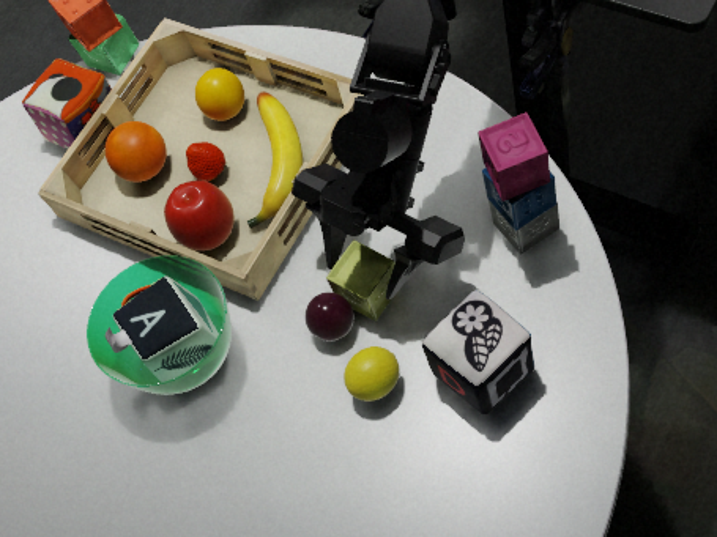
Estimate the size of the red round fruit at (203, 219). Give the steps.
Real size ≈ 8.0 cm
Edges: (173, 189), (224, 240)
Apparent size = √((224 - 173)² + (240 - 189)²) = 72 px
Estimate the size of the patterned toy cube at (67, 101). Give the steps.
Real size ≈ 7.9 cm
Edges: (38, 80), (89, 118)
Apparent size = √((89 - 38)² + (118 - 80)²) = 64 px
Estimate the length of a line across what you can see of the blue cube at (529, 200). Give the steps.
Real size ≈ 7.2 cm
Edges: (488, 199), (555, 202)
Apparent size = √((555 - 488)² + (202 - 199)²) = 67 px
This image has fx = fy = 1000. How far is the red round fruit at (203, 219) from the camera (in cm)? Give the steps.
Depth = focal length · real size / apparent size = 1000 · 8.0 / 72 = 111.1 cm
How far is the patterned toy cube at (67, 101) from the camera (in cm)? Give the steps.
Depth = focal length · real size / apparent size = 1000 · 7.9 / 64 = 123.4 cm
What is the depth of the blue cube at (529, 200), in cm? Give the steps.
Depth = focal length · real size / apparent size = 1000 · 7.2 / 67 = 107.5 cm
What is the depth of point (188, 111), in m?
1.269
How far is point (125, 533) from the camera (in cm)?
105.0
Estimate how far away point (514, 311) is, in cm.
108.6
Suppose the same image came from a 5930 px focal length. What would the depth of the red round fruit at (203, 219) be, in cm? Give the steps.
Depth = focal length · real size / apparent size = 5930 · 8.0 / 72 = 658.9 cm
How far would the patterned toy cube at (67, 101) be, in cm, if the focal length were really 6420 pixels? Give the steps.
Depth = focal length · real size / apparent size = 6420 · 7.9 / 64 = 792.5 cm
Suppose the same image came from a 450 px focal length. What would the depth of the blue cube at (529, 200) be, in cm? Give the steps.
Depth = focal length · real size / apparent size = 450 · 7.2 / 67 = 48.4 cm
